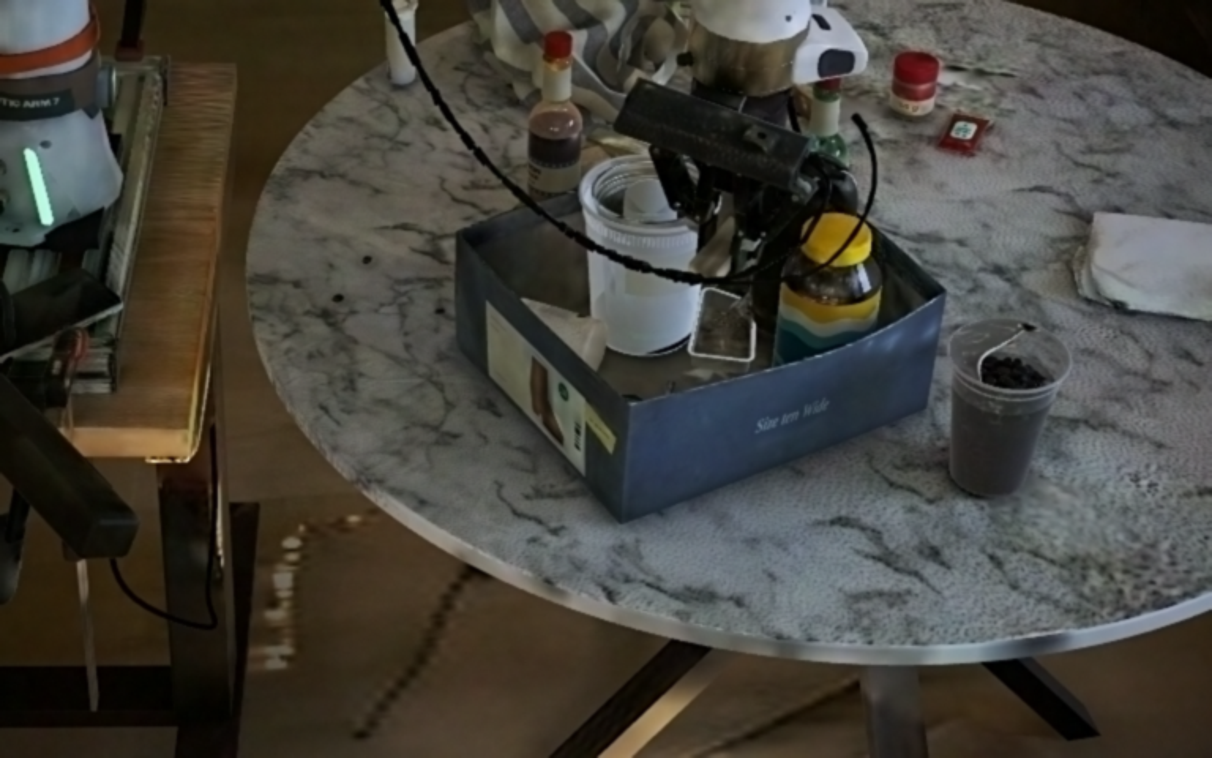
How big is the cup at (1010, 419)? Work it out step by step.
Real span: about 13.7 cm
Edge pixels: (1008, 319), (1012, 492)
Apparent span = sqrt((1012 - 1008)^2 + (492 - 319)^2) = 173 px
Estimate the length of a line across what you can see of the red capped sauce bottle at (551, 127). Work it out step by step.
Real span: about 4.7 cm
Edge pixels: (529, 127), (582, 127)
Apparent span = 582 - 529 = 53 px
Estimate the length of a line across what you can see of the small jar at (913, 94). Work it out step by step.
Real span: about 6.6 cm
Edge pixels: (910, 120), (918, 52)
Apparent span = sqrt((918 - 910)^2 + (120 - 52)^2) = 68 px
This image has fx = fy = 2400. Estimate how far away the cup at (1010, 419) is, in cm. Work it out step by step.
Depth = focal length * real span / apparent span = 2400 * 13.7 / 173 = 190.1 cm
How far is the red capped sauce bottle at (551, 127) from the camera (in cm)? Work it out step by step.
Depth = focal length * real span / apparent span = 2400 * 4.7 / 53 = 212.8 cm
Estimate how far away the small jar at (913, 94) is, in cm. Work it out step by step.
Depth = focal length * real span / apparent span = 2400 * 6.6 / 68 = 232.9 cm
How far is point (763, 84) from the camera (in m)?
1.732
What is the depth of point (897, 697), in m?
2.333
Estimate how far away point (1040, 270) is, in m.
2.143
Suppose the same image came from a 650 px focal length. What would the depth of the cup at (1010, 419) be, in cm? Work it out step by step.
Depth = focal length * real span / apparent span = 650 * 13.7 / 173 = 51.5 cm
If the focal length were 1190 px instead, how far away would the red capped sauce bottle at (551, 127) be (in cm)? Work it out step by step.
Depth = focal length * real span / apparent span = 1190 * 4.7 / 53 = 105.5 cm
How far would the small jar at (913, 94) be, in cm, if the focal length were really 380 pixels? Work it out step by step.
Depth = focal length * real span / apparent span = 380 * 6.6 / 68 = 36.9 cm
